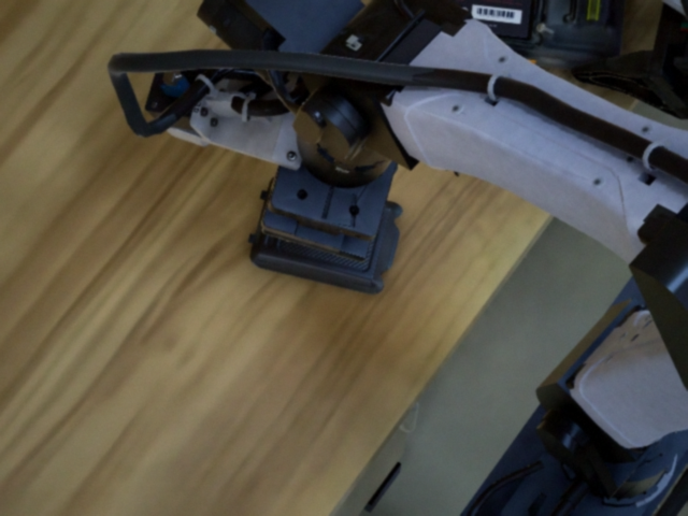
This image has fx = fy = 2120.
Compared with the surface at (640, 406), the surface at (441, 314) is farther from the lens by 0.23 m.
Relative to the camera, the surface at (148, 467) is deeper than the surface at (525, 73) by 0.32 m.
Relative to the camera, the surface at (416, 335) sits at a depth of 1.33 m.
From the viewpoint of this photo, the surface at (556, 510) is 1.27 m away.
